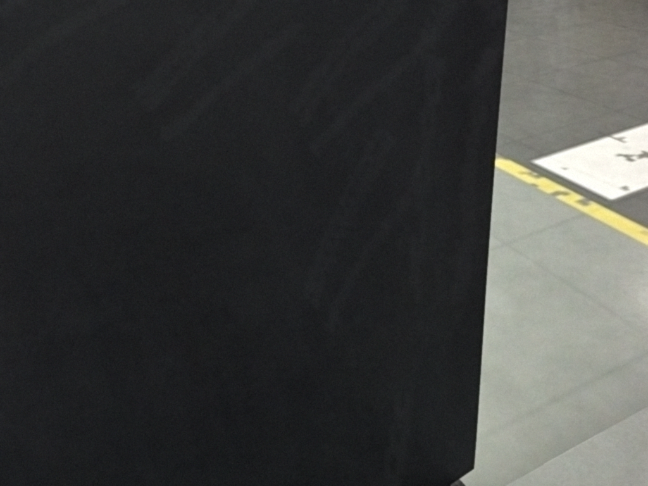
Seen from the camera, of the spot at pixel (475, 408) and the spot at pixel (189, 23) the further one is the spot at pixel (475, 408).
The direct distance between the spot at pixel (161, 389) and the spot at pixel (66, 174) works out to 0.294 m.
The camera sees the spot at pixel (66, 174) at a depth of 0.630 m.
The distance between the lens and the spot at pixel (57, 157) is 0.619 m.
